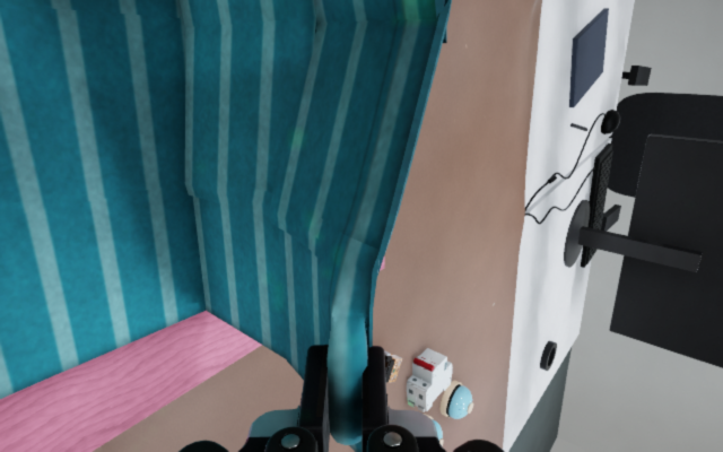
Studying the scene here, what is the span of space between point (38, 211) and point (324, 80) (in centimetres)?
12.9

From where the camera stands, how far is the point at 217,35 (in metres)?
0.212

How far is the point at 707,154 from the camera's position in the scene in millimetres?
1100

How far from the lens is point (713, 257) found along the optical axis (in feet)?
3.852

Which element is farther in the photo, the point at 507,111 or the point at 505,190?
the point at 505,190

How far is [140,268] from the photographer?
23.4 cm

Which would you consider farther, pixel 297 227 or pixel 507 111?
pixel 507 111

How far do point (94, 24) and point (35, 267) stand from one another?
0.338 ft

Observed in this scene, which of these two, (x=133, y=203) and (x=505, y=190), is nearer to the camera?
(x=133, y=203)

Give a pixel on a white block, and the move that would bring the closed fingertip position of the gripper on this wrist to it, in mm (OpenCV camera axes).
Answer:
[430,376], offset (108, 175, 546)

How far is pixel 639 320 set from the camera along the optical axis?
1.353 metres

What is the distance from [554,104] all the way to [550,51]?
12.0 cm

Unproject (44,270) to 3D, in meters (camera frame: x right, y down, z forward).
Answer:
(-0.134, 0.019, 0.200)

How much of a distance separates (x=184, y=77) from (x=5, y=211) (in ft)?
0.314

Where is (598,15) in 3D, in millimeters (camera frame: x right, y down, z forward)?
(525, -467, 1052)

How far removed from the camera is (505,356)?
108.7 centimetres

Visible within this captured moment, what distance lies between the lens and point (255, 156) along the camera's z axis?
0.210m

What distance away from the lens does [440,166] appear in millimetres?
648
